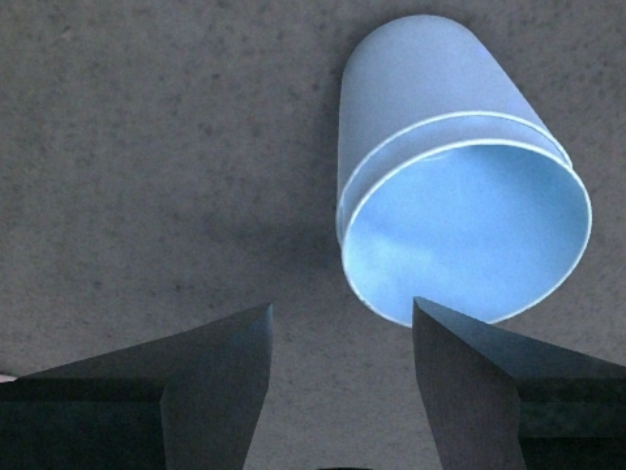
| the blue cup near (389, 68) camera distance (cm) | 29 |
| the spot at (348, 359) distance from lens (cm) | 45 |
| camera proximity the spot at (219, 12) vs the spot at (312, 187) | spot at (219, 12) |
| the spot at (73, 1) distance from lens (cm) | 31 |
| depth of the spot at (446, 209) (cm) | 33 |
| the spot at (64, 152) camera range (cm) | 35 |
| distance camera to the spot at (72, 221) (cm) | 38 |
